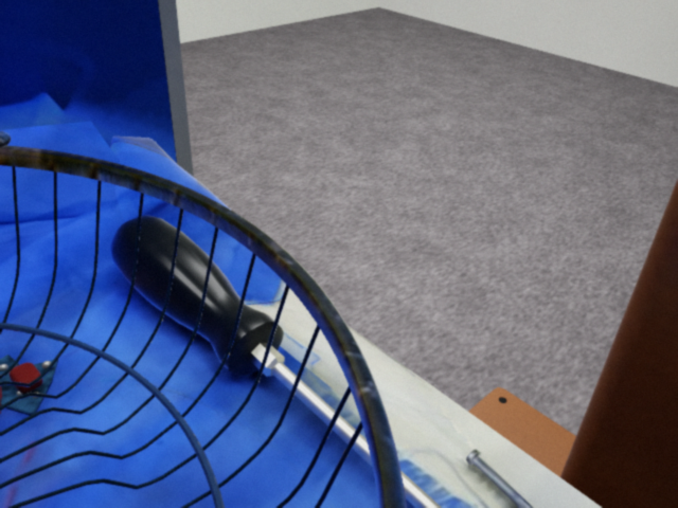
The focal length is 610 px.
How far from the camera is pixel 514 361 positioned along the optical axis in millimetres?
1350

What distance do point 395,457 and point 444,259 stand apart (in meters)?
1.582

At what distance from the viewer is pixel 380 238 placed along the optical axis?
1.743 m

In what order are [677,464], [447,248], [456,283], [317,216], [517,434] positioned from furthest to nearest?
[317,216], [447,248], [456,283], [517,434], [677,464]

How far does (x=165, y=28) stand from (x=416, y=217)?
145.0cm

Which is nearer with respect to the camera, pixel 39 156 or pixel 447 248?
pixel 39 156

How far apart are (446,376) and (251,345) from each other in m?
1.104

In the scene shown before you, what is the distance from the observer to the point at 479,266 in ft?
5.413

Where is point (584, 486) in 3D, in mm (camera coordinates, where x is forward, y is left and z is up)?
(397, -158, -150)

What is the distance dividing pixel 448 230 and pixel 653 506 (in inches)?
57.37

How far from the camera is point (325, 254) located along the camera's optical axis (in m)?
1.665

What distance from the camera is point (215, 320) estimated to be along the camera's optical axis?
26.3 centimetres

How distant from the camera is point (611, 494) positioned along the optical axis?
1.255ft

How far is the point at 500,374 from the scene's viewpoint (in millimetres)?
1316

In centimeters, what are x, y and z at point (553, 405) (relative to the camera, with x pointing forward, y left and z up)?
(124.7, -43.5, -30.8)

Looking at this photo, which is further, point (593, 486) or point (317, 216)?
point (317, 216)

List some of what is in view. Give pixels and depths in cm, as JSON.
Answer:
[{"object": "metal pin", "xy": [505, 485], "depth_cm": 22.1}]

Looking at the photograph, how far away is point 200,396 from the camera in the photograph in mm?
186
